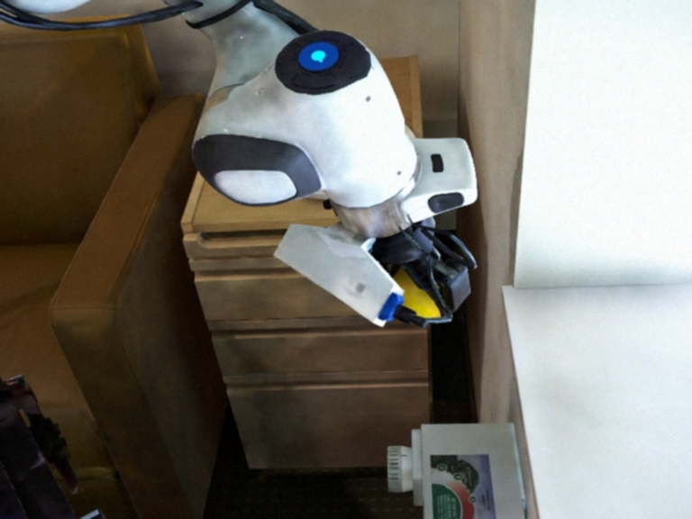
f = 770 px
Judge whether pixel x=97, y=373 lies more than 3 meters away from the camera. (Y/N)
N
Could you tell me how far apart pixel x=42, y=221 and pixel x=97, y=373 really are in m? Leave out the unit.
0.59
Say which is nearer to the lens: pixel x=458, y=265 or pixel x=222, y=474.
pixel x=458, y=265
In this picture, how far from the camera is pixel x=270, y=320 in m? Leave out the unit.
1.33
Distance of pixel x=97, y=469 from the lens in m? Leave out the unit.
1.39
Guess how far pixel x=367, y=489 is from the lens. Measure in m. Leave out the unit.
1.64
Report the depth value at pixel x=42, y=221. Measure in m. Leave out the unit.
1.66
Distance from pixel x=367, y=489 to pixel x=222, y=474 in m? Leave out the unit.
0.33
